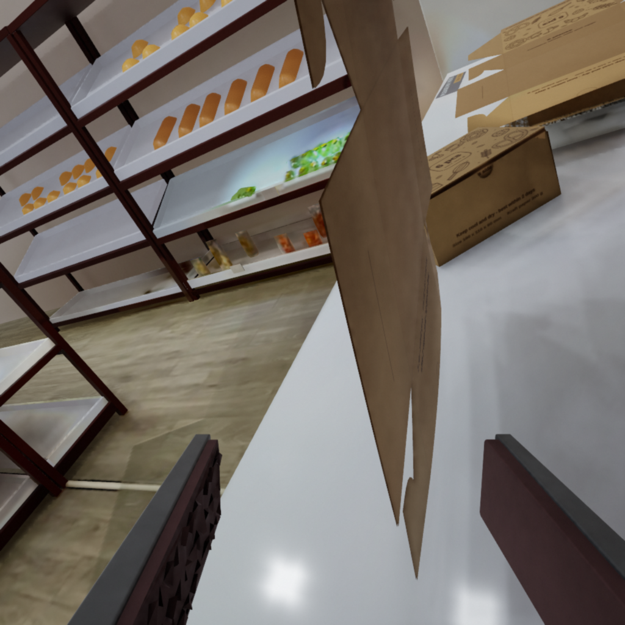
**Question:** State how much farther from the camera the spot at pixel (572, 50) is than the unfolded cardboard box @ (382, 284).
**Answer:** 48.8 cm

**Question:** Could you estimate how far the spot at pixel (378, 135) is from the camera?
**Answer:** 18.5 cm

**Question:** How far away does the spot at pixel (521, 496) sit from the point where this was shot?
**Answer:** 8.9 cm

